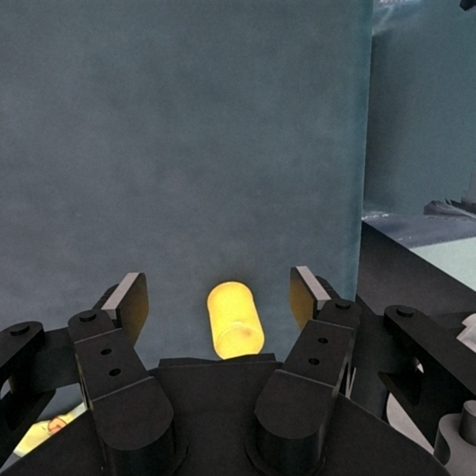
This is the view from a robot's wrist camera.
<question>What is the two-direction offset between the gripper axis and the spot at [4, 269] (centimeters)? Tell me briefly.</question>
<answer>You'd move 15.1 cm left and 1.7 cm down.</answer>
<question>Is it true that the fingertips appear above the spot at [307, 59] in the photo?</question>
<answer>No.</answer>
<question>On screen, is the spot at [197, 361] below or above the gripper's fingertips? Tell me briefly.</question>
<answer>The spot at [197, 361] appears below the gripper's fingertips in the image.</answer>
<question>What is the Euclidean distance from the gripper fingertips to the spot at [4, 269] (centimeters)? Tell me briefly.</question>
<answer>Around 17.0 cm to the spot at [4, 269].</answer>
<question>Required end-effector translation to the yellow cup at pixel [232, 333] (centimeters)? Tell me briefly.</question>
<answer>Go 0.7 cm right, 5.3 cm down and 4.4 cm forward.</answer>
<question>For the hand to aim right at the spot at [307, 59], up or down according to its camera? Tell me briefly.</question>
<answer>Up, in the image.</answer>
